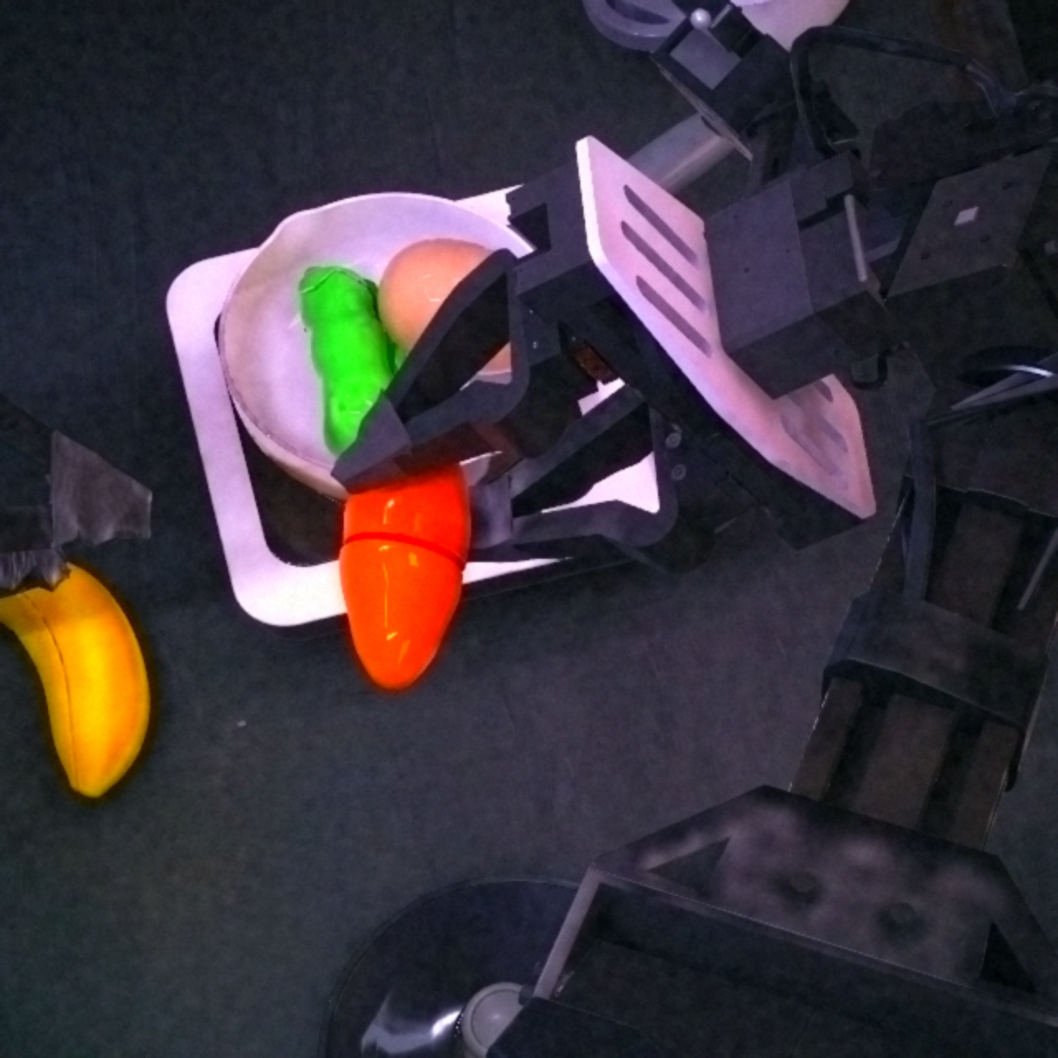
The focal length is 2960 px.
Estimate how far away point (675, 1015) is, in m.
0.550
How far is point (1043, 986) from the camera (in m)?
0.562
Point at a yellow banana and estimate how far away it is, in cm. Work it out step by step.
Location: (96, 714)
Opposite edges: (46, 695), (141, 654)
Size in the image = sqrt((141 - 46)^2 + (695 - 654)^2) = 103 px
Physical size: about 3.4 cm
Distance = focal length * physical size / size in the image = 2960 * 3.4 / 103 = 97.7 cm
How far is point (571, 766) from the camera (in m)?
0.974
